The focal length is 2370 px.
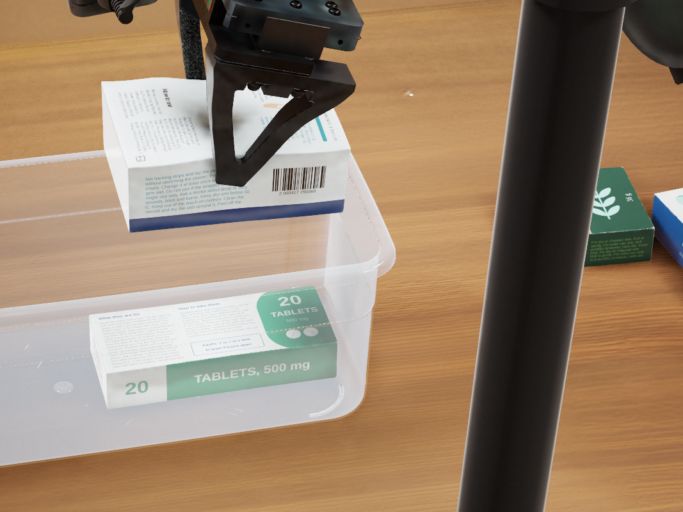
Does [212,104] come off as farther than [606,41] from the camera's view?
Yes

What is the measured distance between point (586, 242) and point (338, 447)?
567 mm

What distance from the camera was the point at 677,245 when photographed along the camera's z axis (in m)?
1.306

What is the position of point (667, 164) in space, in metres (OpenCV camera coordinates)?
(0.191, -0.054, 1.394)

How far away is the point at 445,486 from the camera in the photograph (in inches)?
45.26

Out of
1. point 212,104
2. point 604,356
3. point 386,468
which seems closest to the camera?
point 212,104

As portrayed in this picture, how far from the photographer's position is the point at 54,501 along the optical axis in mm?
1133

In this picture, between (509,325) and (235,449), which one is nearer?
(509,325)

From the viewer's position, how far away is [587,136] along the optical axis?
0.588 m

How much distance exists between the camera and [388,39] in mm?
1507

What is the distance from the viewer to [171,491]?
44.92 inches

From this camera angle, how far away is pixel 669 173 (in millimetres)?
1385

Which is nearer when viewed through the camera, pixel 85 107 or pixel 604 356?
pixel 604 356

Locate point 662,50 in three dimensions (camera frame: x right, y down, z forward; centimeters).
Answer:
(11.7, -7.5, 86.5)

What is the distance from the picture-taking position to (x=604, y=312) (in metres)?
1.271

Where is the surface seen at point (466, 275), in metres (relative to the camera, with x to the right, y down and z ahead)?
(0.068, 0.011, 1.296)

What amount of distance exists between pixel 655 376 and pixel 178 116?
28.7cm

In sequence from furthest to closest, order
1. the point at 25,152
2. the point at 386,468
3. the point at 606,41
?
the point at 25,152, the point at 386,468, the point at 606,41

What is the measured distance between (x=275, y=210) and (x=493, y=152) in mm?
298

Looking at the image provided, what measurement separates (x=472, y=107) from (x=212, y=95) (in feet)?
1.289

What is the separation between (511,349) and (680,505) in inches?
20.98

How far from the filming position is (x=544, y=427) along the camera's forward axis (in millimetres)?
650

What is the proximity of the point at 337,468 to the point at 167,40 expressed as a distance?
0.430m
